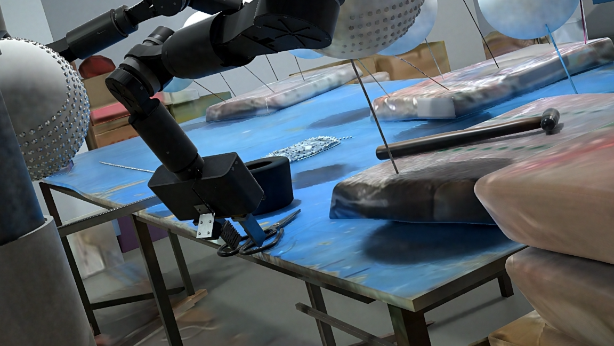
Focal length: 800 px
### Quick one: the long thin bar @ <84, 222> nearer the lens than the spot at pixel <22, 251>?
No

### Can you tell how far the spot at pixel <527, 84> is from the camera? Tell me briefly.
Estimated at 188 cm.

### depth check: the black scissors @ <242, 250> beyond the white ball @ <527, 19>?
No

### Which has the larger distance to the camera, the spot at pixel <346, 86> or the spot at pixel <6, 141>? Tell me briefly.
That would be the spot at pixel <346, 86>.

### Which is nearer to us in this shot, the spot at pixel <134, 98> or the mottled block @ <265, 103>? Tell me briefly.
The spot at pixel <134, 98> is in front.

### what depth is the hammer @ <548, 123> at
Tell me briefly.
Maybe 112 cm.

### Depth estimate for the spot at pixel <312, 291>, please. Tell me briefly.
The depth is 217 cm.

